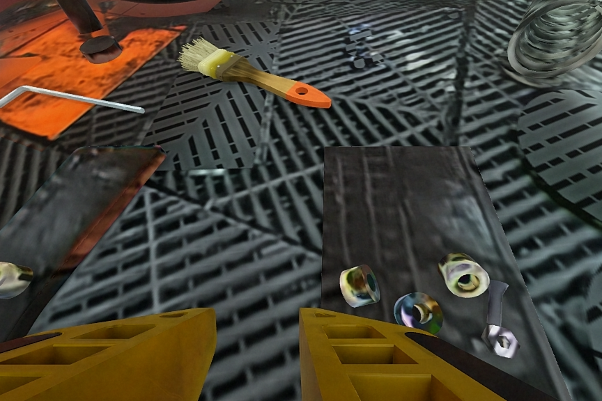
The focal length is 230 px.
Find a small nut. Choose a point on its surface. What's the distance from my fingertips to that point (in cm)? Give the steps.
Where the fingertips would meet: at (257, 326), depth ≈ 7.4 cm
Small nut: at (510, 348), depth ≈ 10.3 cm
Forward = object depth - fingertip depth = 10.3 - 7.4 = 2.9 cm
Right of the fingertips ≈ 10.9 cm
Down from the fingertips ≈ 2.6 cm
Straight-line distance = √(forward² + right² + down²) = √(2.9² + 10.9² + 2.6²) = 11.6 cm
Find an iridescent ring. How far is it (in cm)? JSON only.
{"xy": [402, 308], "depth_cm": 10.6}
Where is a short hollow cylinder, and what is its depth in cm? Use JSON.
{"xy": [352, 283], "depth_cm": 10.8}
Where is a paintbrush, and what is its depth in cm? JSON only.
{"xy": [236, 67], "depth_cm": 22.8}
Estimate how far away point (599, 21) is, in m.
0.20
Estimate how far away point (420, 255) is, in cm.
13.0
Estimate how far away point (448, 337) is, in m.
0.11
